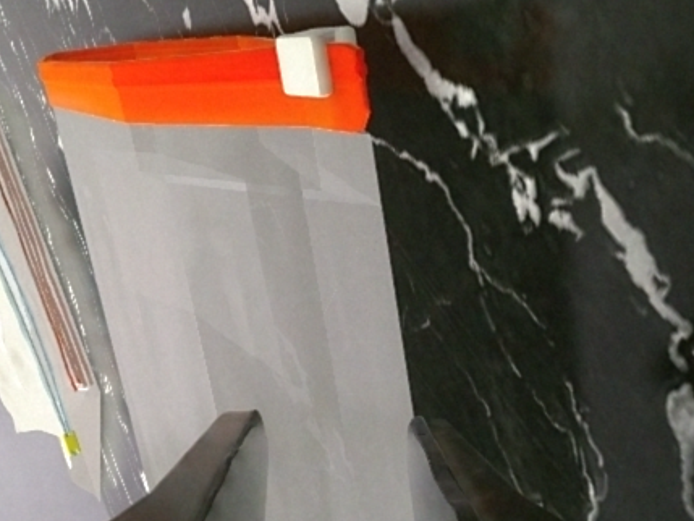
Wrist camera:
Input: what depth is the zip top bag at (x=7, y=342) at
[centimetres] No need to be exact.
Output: Roughly 71 cm from the viewpoint.
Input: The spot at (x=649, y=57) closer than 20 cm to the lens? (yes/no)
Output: Yes
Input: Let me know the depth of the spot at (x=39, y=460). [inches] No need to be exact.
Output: 35 in from the camera.
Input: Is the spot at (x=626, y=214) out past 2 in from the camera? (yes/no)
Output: Yes
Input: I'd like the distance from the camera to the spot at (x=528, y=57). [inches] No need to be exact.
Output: Maybe 6 in.
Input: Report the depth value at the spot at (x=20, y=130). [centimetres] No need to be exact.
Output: It's about 65 cm away.
